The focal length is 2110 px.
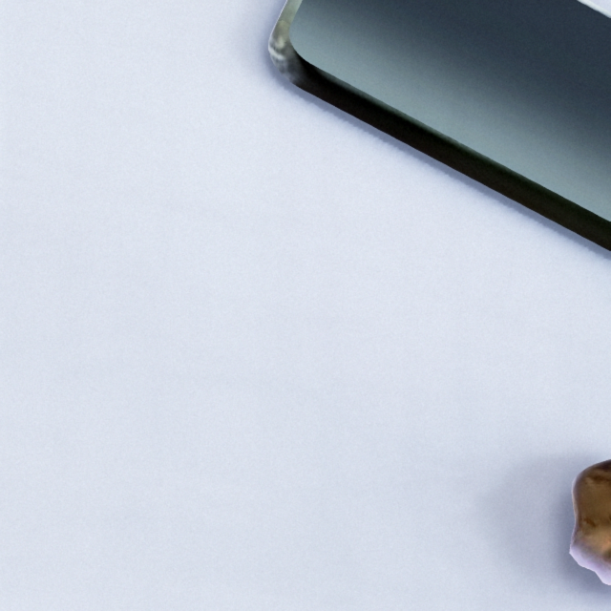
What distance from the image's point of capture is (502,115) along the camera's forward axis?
0.571 metres

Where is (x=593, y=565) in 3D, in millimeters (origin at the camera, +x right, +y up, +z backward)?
(68, -61, -497)

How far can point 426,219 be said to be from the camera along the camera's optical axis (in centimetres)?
55.3

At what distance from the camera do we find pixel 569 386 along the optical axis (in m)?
0.540

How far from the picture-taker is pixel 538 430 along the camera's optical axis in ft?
1.734

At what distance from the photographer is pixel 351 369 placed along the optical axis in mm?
517

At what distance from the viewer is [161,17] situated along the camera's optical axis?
0.557 m

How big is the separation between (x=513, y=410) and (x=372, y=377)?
1.50 inches

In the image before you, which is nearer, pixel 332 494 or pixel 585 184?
pixel 332 494

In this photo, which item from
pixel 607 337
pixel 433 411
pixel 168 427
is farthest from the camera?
pixel 607 337

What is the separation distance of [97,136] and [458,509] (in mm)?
129

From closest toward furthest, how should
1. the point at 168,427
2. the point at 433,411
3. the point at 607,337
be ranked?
1. the point at 168,427
2. the point at 433,411
3. the point at 607,337

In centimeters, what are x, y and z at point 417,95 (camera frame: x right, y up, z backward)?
(3.0, 5.6, -56.3)

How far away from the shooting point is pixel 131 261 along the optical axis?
0.510m

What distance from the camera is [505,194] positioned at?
1.849ft

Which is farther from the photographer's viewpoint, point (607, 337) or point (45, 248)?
point (607, 337)

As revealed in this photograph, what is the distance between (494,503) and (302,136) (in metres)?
0.112

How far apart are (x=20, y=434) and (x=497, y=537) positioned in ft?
0.387

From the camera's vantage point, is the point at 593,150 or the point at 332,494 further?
the point at 593,150

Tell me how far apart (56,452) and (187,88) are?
119 millimetres

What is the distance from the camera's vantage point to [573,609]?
50.2 centimetres

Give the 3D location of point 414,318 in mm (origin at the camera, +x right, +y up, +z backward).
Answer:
(28, -3, -533)

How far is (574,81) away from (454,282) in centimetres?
8.0
